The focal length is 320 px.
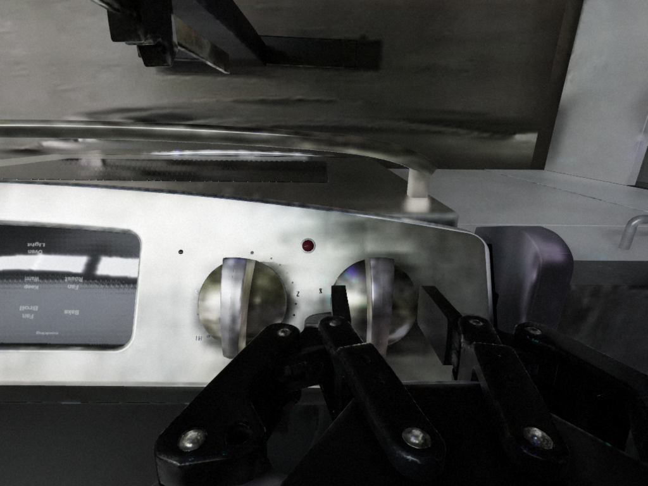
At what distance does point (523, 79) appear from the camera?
0.979m

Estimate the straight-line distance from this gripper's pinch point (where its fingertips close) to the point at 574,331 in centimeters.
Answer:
12.5

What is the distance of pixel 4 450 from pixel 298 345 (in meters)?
0.251

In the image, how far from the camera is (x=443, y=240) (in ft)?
0.681

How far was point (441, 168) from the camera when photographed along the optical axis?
1065 mm

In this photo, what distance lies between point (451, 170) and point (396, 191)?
22.98 inches

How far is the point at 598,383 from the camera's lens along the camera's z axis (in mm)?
96

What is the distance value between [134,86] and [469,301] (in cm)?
114.2

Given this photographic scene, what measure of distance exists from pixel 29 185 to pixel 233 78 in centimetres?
89.3

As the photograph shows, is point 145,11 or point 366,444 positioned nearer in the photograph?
point 366,444

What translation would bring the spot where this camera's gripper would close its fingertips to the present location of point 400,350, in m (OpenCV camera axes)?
(0.017, 0.034, 0.028)

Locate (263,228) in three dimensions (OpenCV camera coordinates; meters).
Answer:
(-0.039, -0.010, 0.208)

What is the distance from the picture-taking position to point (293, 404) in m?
0.116

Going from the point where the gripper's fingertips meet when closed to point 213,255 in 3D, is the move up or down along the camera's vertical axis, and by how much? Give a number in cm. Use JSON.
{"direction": "up", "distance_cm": 2.3}

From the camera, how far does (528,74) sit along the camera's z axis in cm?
97.4

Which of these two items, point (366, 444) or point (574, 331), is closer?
point (366, 444)

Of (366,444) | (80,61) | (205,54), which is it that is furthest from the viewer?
(80,61)

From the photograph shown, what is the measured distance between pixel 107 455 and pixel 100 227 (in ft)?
0.504

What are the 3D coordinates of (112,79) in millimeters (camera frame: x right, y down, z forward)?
(-635, -490, 973)

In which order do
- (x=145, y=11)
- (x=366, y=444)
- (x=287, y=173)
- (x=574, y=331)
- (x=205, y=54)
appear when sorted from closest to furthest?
(x=366, y=444) → (x=145, y=11) → (x=574, y=331) → (x=205, y=54) → (x=287, y=173)

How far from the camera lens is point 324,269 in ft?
0.671

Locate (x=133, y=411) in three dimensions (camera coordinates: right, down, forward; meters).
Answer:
(-0.121, 0.107, 0.206)

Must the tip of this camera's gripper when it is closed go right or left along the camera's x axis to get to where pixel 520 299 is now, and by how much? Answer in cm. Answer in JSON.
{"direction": "right", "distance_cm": 8.7}

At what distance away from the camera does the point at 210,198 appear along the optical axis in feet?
0.693

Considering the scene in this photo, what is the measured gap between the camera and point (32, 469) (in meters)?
0.223

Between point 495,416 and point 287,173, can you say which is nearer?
point 495,416

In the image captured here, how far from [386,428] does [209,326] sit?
0.457 ft
